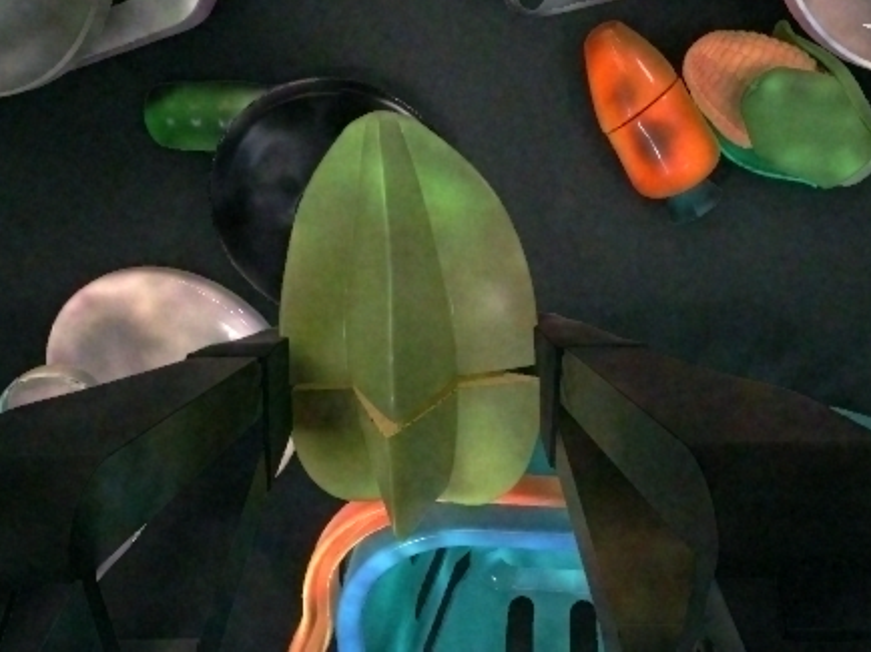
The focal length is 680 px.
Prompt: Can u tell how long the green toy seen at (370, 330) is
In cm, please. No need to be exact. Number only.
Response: 7

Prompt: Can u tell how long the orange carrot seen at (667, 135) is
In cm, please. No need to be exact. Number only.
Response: 8

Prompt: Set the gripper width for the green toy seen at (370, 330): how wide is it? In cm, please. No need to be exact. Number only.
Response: 4

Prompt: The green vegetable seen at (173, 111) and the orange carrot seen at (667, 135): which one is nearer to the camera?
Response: orange carrot

